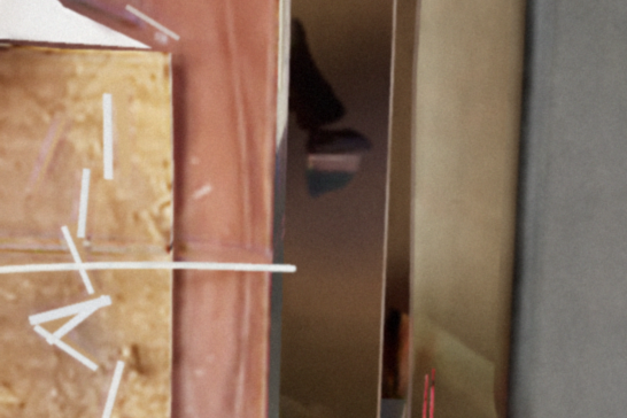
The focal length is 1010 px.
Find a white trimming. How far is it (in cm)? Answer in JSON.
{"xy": [105, 301], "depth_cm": 25.3}
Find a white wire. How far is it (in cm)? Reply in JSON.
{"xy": [187, 265], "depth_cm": 25.2}
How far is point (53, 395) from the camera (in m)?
0.259
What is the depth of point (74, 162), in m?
0.251
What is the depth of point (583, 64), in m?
0.775
